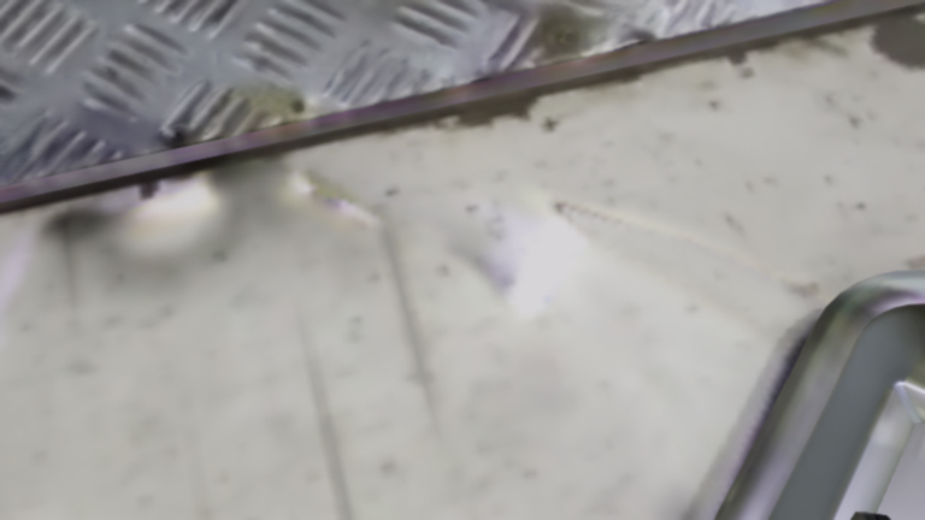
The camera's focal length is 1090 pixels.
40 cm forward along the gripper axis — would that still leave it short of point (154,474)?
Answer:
no
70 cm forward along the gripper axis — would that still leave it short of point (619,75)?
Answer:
no
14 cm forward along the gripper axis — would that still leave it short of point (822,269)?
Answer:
yes
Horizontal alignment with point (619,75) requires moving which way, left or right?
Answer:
right
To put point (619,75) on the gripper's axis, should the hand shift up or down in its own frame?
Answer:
down
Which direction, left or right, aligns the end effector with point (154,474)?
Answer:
left
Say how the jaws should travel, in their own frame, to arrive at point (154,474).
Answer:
left 10 cm / down 15 cm / forward 18 cm
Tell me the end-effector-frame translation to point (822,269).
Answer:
right 13 cm / down 11 cm / forward 24 cm
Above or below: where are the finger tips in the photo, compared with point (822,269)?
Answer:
below
